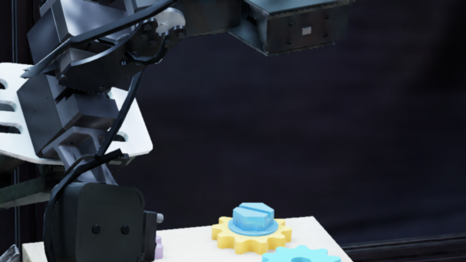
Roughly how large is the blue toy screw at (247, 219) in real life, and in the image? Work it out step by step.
Actual size ≈ 3.0 cm
Edges: (230, 219), (273, 219)
Apparent size = 273 - 230 = 43 px
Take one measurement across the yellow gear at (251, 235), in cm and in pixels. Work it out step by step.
Actual size ≈ 5.4 cm
Edges: (211, 234), (291, 237)
Apparent size = sqrt((291 - 211)^2 + (237 - 234)^2) = 80 px
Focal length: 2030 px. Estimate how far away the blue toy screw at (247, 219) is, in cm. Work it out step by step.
Distance from the camera = focal length * actual size / apparent size = 2030 * 3.0 / 43 = 141.6 cm
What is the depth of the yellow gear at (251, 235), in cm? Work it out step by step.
Distance from the camera = focal length * actual size / apparent size = 2030 * 5.4 / 80 = 137.0 cm
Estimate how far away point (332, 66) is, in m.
1.592
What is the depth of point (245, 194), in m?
1.610
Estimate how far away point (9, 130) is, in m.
1.218
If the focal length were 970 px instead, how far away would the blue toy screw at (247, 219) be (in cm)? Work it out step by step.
Distance from the camera = focal length * actual size / apparent size = 970 * 3.0 / 43 = 67.7 cm
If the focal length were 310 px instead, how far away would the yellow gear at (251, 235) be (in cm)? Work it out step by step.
Distance from the camera = focal length * actual size / apparent size = 310 * 5.4 / 80 = 20.9 cm
